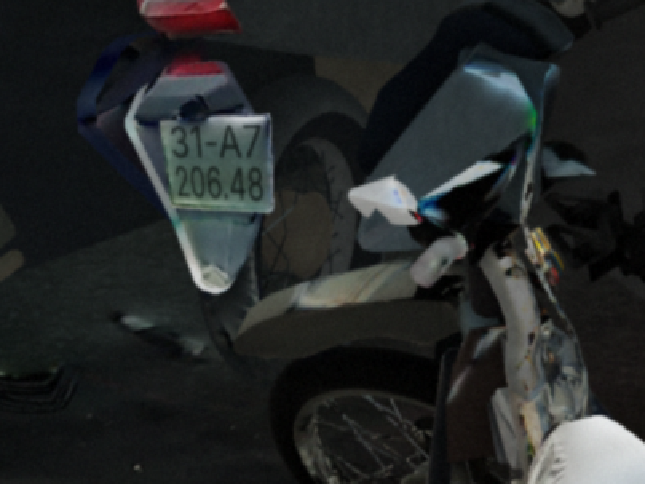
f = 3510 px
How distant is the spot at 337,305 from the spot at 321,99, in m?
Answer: approx. 0.91 meters
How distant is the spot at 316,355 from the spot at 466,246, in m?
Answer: approx. 0.71 meters
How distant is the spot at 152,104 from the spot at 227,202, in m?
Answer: approx. 0.18 meters
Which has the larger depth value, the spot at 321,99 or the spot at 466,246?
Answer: the spot at 321,99
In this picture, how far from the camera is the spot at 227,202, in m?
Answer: approx. 5.01 meters
